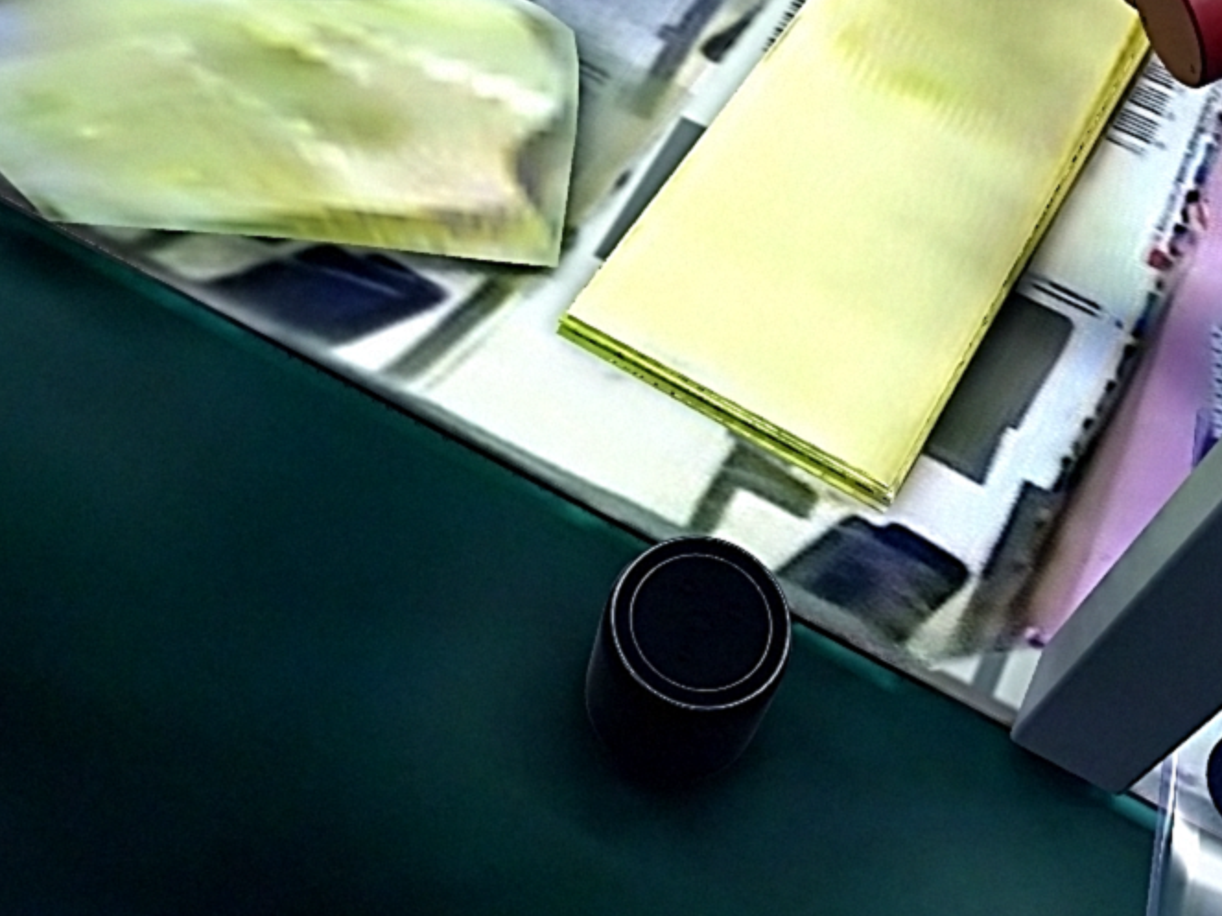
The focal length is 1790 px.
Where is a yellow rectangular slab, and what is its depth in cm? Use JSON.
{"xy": [817, 301], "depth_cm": 80.4}
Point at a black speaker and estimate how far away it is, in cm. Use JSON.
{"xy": [666, 697], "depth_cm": 62.9}
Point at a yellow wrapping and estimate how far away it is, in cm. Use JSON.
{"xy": [242, 85], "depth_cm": 84.1}
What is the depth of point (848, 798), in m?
0.70
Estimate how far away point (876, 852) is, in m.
0.69
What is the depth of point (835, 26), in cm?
89.5
